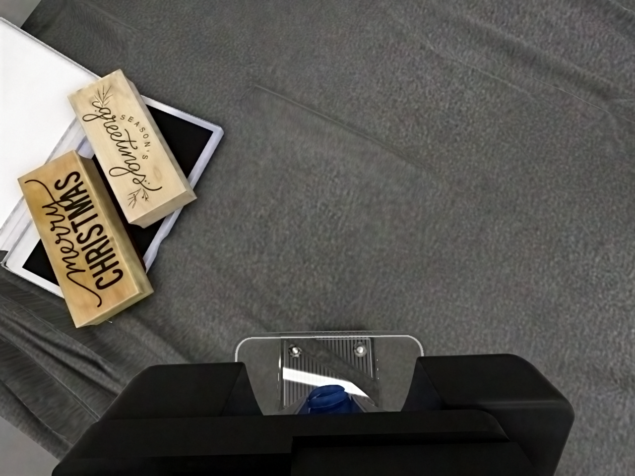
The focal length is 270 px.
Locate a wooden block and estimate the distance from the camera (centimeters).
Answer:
(148, 176), 21.3 centimeters

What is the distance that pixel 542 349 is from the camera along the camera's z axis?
0.694 ft

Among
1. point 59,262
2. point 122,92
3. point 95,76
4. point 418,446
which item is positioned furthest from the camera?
point 95,76

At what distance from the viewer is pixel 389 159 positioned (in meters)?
0.232

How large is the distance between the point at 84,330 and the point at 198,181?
0.505ft

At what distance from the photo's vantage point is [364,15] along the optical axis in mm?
277

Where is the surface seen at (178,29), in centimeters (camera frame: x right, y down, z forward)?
(-14.7, -22.0, 28.1)

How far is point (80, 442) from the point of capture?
0.035 meters

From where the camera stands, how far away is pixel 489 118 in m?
0.251

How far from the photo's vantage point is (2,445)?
460 mm

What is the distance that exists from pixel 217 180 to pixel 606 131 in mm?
363

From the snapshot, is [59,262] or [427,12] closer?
[59,262]

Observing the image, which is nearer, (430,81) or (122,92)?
(122,92)

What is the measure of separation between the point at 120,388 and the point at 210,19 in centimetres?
35.6

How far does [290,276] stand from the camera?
22.7 cm

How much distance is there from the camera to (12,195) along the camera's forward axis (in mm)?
238

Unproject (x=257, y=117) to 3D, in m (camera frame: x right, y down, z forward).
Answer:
(-0.058, -0.116, 0.256)

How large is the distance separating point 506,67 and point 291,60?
0.210 m
